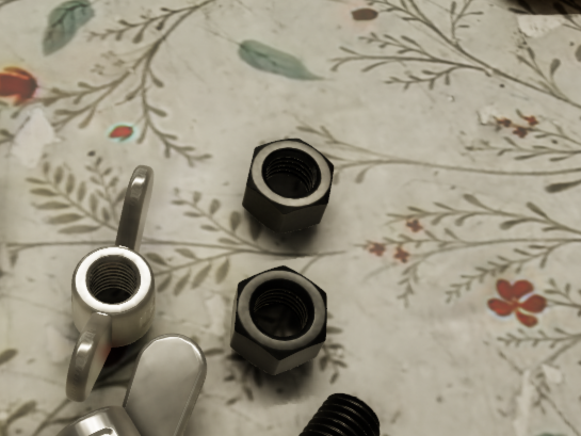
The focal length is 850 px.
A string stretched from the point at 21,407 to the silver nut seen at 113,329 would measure 26 millimetres.
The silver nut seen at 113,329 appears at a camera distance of 183 millimetres.
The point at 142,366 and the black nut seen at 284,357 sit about 31 millimetres from each other.
